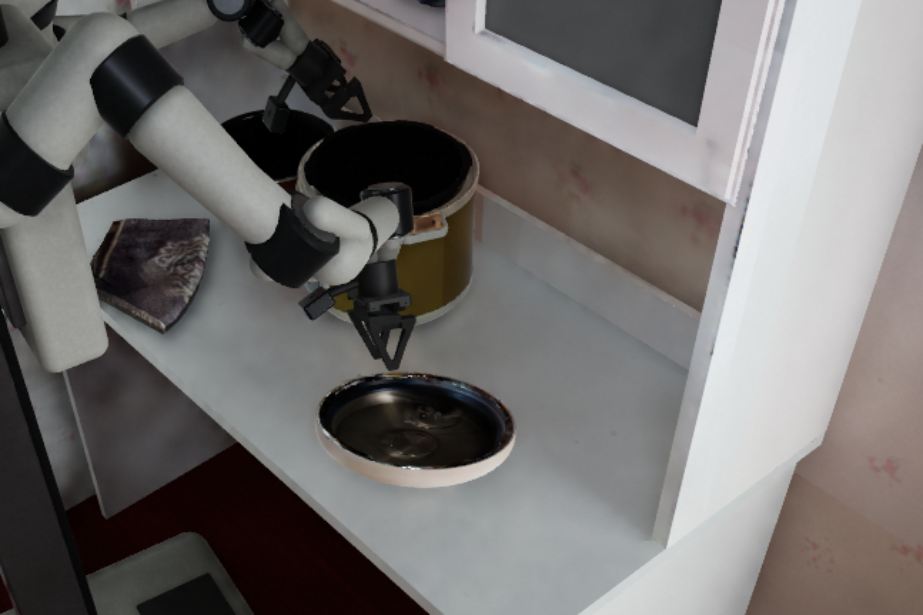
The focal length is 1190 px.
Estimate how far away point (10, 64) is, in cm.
124.7
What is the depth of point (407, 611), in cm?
237.5
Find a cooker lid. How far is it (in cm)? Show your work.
Position in the image: (380, 438)
Edges: (315, 430), (516, 430)
Size in the image = 516 - 315 = 201 px
True size: about 26.0 cm
Distance from the camera = focal length * true size / size in the image = 1190 * 26.0 / 201 = 153.9 cm
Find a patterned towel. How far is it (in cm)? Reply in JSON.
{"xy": [163, 287], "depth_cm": 189.2}
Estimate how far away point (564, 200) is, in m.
1.814
